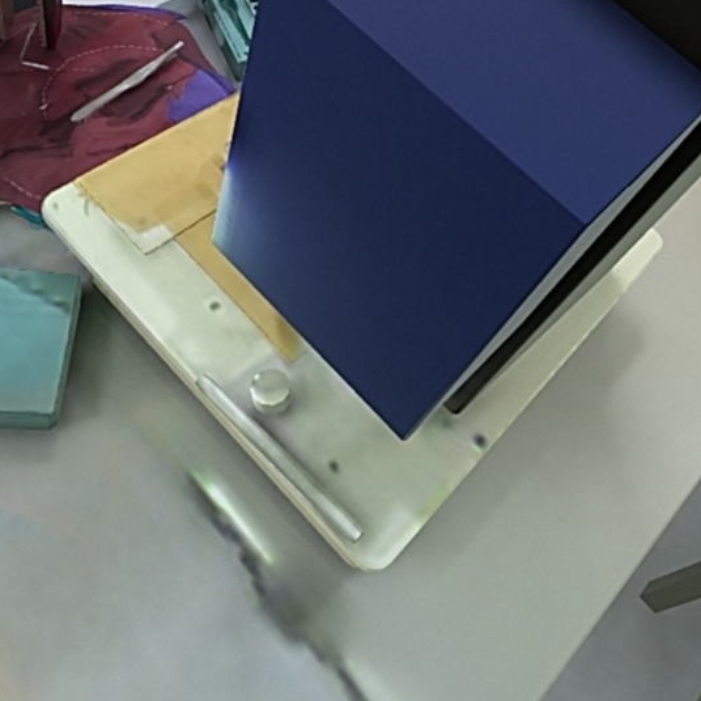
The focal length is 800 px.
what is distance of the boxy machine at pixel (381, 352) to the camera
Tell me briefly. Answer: The boxy machine at pixel (381, 352) sits about 24.0 cm away.
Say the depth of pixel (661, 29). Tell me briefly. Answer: It's 18.7 cm away.
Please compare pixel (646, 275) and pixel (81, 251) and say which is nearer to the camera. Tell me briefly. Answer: Pixel (81, 251) is in front.
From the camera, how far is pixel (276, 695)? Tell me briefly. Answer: Maybe 36.3 cm.
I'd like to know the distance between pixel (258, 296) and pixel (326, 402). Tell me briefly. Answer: About 5.8 cm apart.
